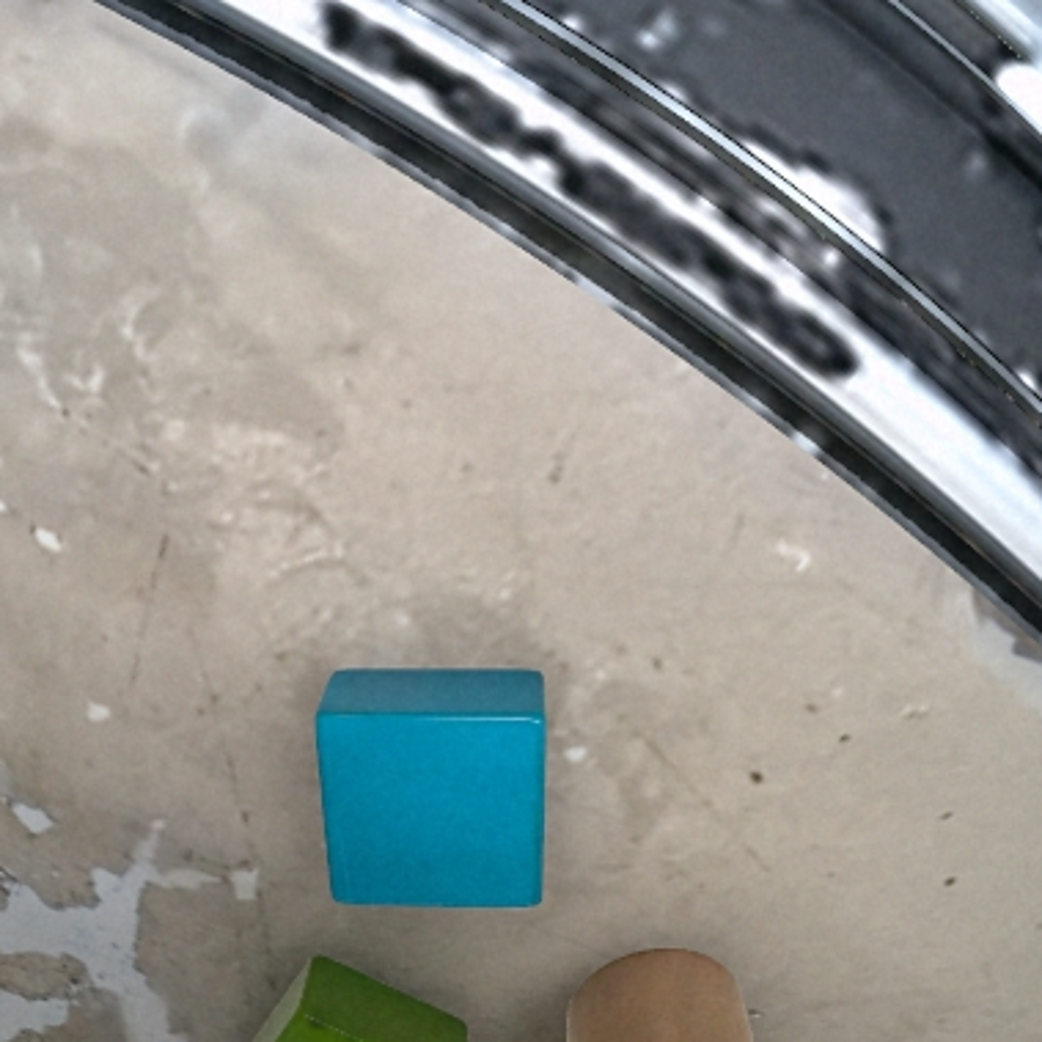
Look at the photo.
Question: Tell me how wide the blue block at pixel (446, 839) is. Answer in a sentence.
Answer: Measured across, the blue block at pixel (446, 839) comes to 2.9 centimetres.

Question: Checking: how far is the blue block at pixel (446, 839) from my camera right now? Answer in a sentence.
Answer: Seen from the camera, the blue block at pixel (446, 839) lies at a depth of 13.0 centimetres.

